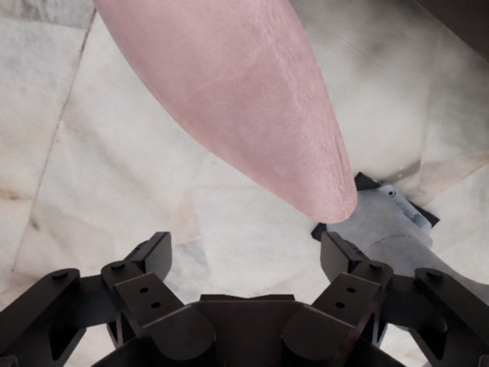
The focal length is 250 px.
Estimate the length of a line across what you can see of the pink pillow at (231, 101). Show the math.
True size: about 13.3 cm
Endpoints: (184, 130), (313, 52)
Size in pixels = sqrt((313 - 184)^2 + (130 - 52)^2) = 151 px
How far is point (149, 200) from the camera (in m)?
0.547
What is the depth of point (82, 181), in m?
0.532
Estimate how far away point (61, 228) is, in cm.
58.0
